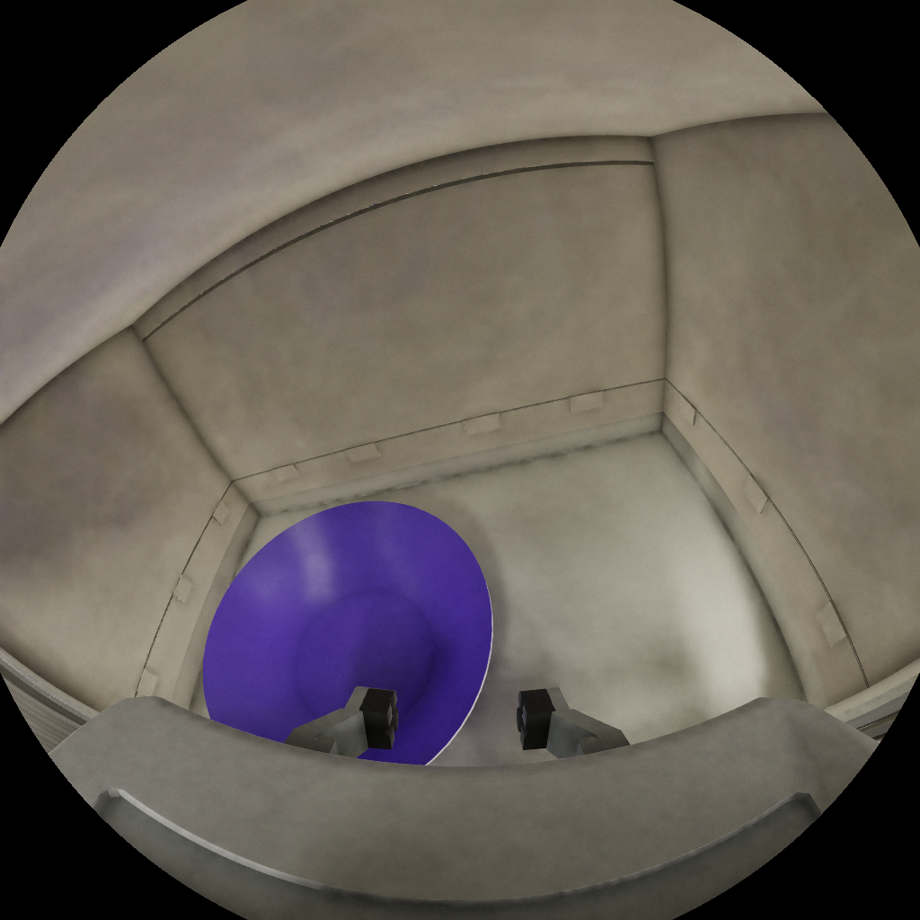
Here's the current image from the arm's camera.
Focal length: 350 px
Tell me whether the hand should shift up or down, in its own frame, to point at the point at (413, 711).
down

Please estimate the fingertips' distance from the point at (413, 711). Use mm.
81

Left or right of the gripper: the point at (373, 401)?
left

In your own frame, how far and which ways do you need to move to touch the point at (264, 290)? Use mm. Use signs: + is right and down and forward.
(-143, -221, 90)

